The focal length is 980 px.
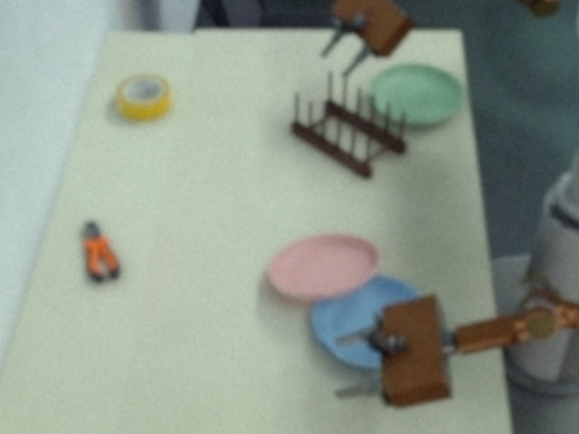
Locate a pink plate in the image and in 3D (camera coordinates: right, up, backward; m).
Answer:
[337, 258], at (0.084, -0.072, -1.727)

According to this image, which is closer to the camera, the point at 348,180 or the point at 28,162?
the point at 28,162

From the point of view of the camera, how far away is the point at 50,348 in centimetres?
160.3

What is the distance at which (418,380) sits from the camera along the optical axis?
4.345ft

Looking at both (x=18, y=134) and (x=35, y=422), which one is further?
(x=18, y=134)

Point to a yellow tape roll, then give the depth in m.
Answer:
(135, 114), 2.009 m

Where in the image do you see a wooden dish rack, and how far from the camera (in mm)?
(363, 124), 1980 mm

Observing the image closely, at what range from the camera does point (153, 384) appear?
155.1 cm

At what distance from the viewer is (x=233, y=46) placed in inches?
86.99

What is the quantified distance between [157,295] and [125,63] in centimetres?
69.2

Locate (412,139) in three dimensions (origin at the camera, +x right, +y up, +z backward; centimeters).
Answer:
(24.6, 15.4, -197.7)

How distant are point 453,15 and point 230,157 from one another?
1.932 meters

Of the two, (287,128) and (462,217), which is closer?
(462,217)

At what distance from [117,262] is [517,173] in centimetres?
165.2

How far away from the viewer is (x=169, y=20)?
10.135 ft

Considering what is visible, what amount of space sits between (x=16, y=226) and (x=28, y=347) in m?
0.205

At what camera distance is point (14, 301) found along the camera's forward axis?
163.7 cm

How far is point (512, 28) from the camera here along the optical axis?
3.568m

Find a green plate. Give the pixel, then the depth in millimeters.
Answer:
[395, 85], 2094 millimeters

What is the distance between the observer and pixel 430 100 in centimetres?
205.7

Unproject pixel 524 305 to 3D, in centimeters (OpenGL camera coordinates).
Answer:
(32.0, -12.1, -135.2)
